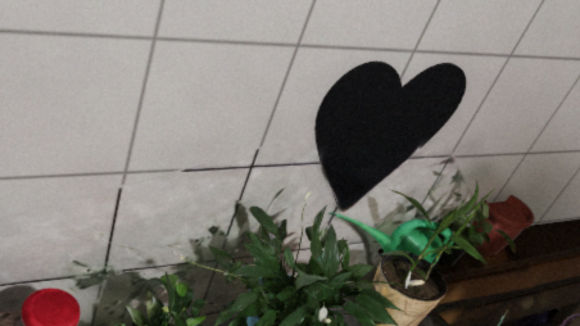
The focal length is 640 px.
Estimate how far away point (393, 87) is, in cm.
148.8
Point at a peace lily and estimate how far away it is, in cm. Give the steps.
Position in the image: (307, 307)
Edges: (226, 280), (397, 307)
Size in pixels = √((397 - 226)² + (307 - 280)²) = 173 px
Real size ≈ 37.0 cm
Depth = focal length × real size / size in pixels = 640 × 37.0 / 173 = 136.9 cm
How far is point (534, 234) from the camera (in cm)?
219.6
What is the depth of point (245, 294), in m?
1.331
